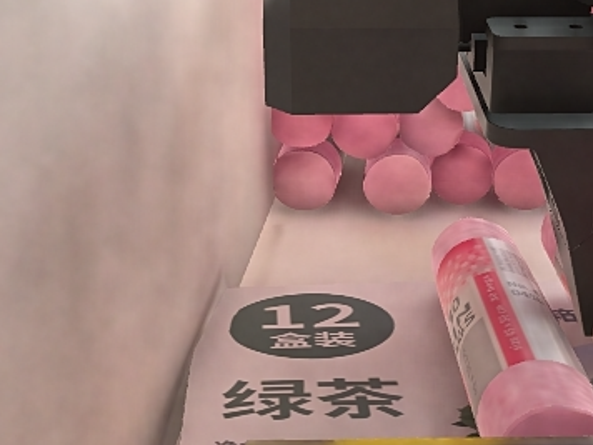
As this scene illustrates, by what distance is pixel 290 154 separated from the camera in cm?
43.3

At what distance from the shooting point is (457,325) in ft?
0.880

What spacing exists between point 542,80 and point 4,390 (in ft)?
0.396

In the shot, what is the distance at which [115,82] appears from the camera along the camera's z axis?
0.714 ft

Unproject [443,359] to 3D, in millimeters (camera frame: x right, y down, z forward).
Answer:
(41, 38, 288)

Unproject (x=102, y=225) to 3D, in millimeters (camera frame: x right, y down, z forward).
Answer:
(-38, 0, 213)

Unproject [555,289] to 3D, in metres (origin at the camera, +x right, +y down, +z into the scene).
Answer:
(0.085, 0.022, 0.336)

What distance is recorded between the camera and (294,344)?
29.9cm

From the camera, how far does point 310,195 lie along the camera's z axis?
43.9cm

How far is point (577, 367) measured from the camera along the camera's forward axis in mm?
231

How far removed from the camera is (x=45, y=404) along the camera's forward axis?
0.608ft

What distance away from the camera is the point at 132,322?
23.7cm

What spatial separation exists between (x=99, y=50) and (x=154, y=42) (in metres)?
0.042

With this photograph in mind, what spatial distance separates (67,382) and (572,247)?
115 millimetres

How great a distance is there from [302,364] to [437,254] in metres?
0.058

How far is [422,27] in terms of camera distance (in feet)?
0.656
